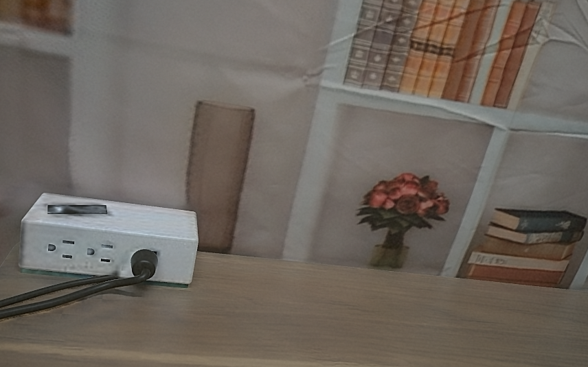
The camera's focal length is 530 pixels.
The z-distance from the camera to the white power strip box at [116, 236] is 42.8 cm.
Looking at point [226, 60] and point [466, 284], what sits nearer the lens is point [226, 60].
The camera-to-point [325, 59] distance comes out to 47.2 cm.
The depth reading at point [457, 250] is 59.5 cm.
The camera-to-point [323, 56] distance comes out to 47.0 cm.
